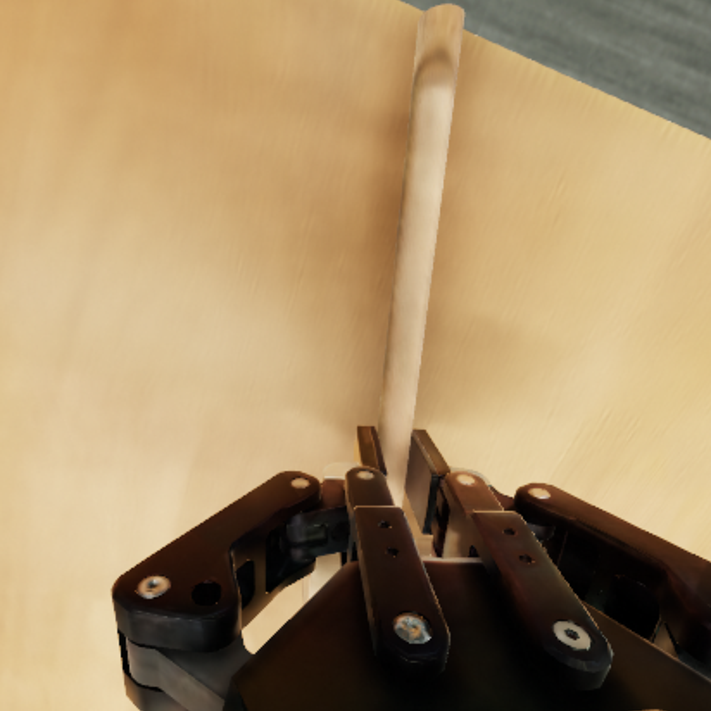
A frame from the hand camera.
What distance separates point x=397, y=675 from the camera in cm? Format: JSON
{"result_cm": 6.3}
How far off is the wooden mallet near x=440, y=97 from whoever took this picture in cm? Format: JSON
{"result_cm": 13.9}
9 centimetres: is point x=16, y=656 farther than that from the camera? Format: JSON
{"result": true}
